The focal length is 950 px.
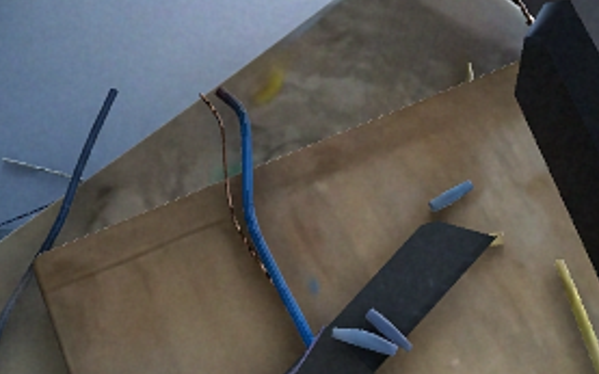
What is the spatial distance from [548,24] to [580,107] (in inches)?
0.76

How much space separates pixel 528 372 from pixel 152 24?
0.677m

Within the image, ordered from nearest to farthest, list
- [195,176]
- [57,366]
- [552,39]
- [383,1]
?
[552,39] → [57,366] → [195,176] → [383,1]

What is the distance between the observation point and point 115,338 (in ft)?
0.946

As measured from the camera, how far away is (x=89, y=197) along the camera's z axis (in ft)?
1.106

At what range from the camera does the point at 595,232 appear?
0.533ft

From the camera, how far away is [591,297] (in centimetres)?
29.4

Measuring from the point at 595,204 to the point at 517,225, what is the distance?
146mm

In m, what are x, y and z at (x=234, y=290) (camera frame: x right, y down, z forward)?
(-0.020, 0.032, 0.295)

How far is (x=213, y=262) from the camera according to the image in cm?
29.8

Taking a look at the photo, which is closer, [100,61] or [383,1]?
[383,1]

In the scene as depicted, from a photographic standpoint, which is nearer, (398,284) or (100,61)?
(398,284)

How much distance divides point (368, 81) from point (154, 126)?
518 millimetres

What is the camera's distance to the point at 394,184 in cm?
31.0

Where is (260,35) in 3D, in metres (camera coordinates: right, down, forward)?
(-0.037, -0.142, 0.890)

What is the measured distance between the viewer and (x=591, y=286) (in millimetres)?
296

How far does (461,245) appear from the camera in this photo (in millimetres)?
277

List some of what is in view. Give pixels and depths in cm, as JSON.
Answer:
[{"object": "long blue wire", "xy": [290, 305], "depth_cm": 28.8}]
